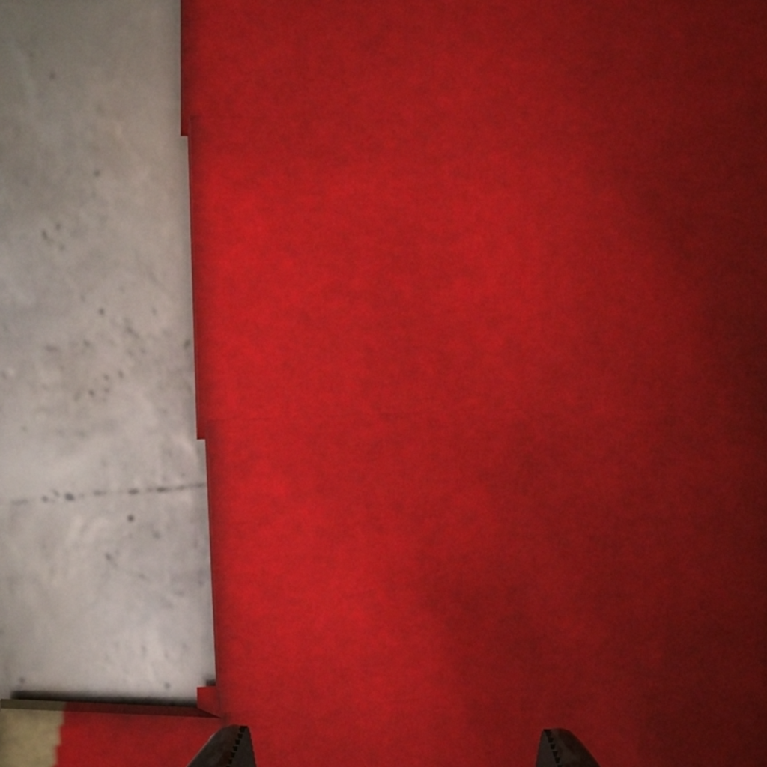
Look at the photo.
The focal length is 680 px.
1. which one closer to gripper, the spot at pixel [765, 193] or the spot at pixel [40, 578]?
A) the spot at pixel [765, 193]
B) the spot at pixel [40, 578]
B) the spot at pixel [40, 578]
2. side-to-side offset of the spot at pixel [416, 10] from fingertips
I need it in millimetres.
3 mm to the right
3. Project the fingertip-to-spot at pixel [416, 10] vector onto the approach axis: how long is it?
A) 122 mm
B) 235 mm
A) 122 mm
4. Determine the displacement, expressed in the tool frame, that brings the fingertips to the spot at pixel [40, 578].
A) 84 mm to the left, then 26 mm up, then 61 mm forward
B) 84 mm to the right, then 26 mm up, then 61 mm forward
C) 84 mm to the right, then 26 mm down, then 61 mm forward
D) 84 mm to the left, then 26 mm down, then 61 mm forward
D) 84 mm to the left, then 26 mm down, then 61 mm forward
